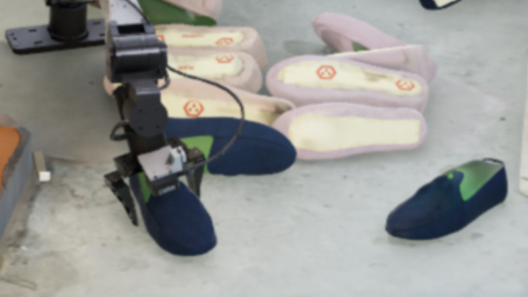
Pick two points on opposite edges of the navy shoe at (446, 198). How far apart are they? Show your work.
Actual size ≈ 8.7 cm
Endpoints: (433, 178), (464, 227)
Apparent size = sqrt((464 - 433)^2 + (227 - 178)^2) = 58 px
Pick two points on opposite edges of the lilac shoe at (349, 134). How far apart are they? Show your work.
Actual size ≈ 8.1 cm
Endpoints: (349, 103), (349, 154)
Apparent size = 154 - 103 = 51 px
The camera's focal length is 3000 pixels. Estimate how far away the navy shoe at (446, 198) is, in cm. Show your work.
Distance from the camera = focal length * actual size / apparent size = 3000 * 8.7 / 58 = 450.0 cm
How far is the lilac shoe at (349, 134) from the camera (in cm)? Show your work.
Distance from the camera = focal length * actual size / apparent size = 3000 * 8.1 / 51 = 476.5 cm
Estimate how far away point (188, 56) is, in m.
4.763
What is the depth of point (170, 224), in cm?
441.1
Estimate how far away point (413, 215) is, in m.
4.461
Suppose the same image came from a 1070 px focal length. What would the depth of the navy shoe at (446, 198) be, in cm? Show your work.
Distance from the camera = focal length * actual size / apparent size = 1070 * 8.7 / 58 = 160.5 cm
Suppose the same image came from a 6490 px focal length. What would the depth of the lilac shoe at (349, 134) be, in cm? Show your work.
Distance from the camera = focal length * actual size / apparent size = 6490 * 8.1 / 51 = 1030.8 cm
